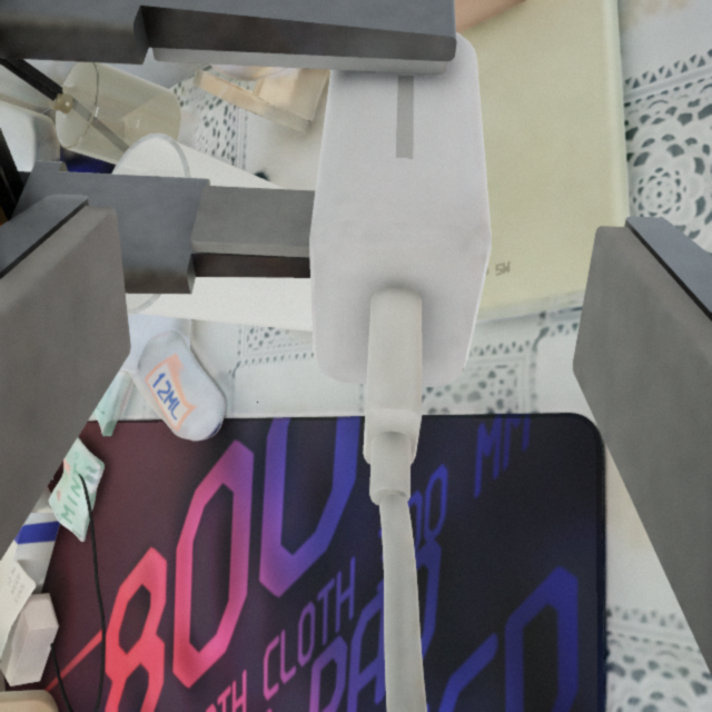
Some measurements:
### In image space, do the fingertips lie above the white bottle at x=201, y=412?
Yes.

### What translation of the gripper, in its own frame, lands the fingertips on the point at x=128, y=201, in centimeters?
Measured from the fingertips in the tool frame, the point at x=128, y=201 lies 5.2 centimeters to the left, 1.6 centimeters down and 8.8 centimeters forward.

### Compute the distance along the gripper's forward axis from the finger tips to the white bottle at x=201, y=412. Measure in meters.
About 0.326 meters, forward only.

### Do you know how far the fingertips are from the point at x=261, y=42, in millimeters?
Around 59 millimeters, I'd say.

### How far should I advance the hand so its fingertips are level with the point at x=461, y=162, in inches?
The point at x=461, y=162 is 1.4 inches ahead.

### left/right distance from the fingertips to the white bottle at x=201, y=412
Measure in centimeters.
10.1 centimeters to the left, roughly.

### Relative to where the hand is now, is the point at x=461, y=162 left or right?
I'm going with right.

